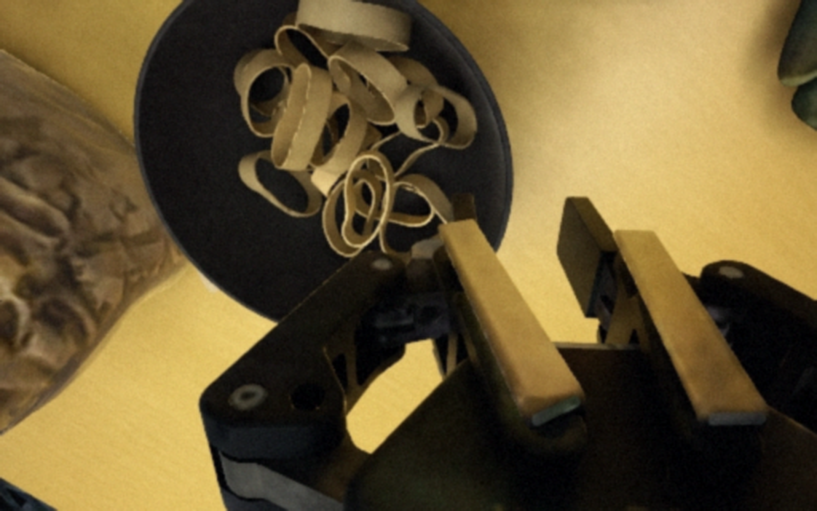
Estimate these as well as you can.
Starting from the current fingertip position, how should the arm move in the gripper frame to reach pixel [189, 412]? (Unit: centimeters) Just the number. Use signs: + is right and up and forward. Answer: [-22.6, -25.6, 14.7]
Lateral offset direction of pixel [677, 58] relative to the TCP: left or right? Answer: right
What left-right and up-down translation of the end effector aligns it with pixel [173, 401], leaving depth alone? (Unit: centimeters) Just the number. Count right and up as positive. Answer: [-23.8, -24.5]
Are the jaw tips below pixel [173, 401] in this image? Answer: no
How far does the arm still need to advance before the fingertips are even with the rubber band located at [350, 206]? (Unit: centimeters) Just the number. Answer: 8.3
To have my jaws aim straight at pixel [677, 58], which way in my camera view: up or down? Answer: up
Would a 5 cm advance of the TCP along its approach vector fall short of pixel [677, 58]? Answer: yes
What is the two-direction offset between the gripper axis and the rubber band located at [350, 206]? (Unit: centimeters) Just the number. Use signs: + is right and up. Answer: [-6.8, -3.3]
